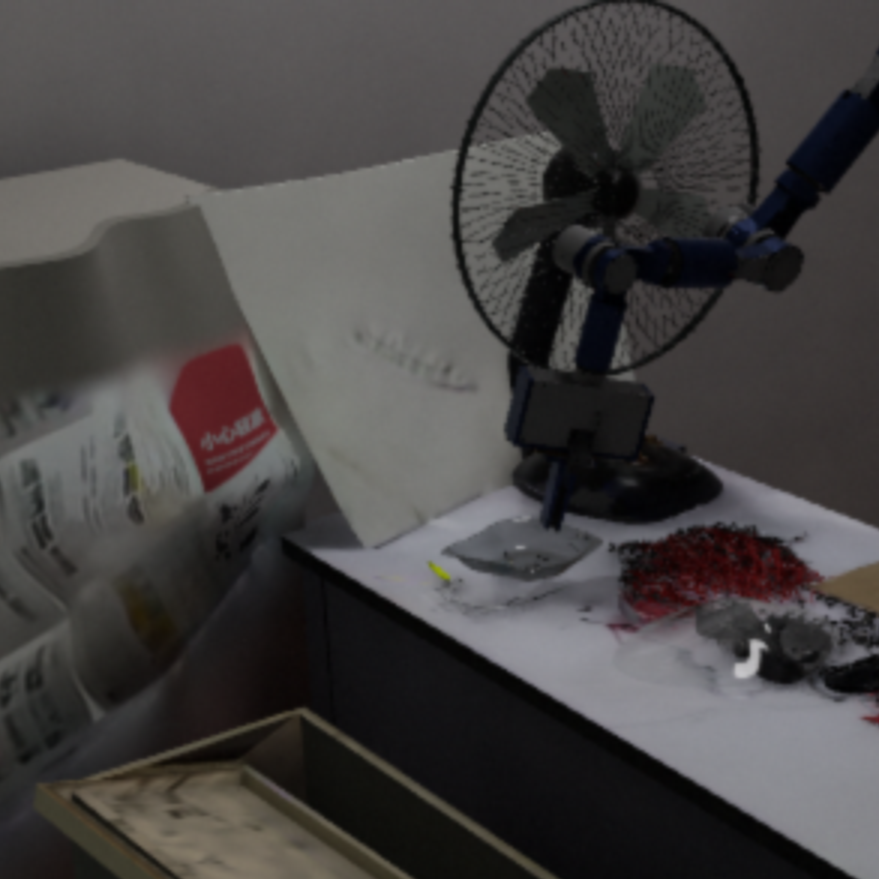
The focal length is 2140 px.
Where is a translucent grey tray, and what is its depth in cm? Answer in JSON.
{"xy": [553, 547], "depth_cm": 262.1}
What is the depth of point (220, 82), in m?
3.026
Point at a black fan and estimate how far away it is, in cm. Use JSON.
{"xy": [577, 187], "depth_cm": 266.8}
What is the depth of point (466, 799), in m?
2.505
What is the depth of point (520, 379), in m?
2.450
